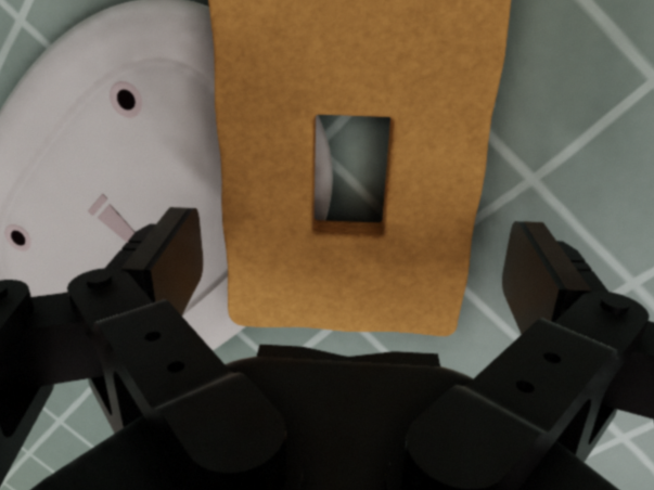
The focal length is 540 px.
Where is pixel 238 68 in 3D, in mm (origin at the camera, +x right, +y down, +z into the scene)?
(-23, -45, 138)

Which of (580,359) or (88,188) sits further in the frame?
(88,188)

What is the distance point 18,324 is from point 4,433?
0.064ft

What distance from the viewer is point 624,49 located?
0.137 m

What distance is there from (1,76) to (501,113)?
163 mm

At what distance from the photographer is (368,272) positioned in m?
0.164

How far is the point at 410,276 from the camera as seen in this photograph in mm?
164

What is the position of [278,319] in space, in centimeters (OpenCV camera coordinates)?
(-1.6, 2.4, 17.3)

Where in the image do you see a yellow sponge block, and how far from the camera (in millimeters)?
(270,35), 134 millimeters

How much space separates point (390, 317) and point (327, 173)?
4.9cm

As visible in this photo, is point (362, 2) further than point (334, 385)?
Yes

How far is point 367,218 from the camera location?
0.174 meters

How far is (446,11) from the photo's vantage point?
0.130 meters

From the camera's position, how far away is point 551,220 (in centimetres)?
16.1

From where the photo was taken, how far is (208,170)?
0.172m

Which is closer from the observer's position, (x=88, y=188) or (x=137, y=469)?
(x=137, y=469)

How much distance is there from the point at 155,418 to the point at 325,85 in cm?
9.6

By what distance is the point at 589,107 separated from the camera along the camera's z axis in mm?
145
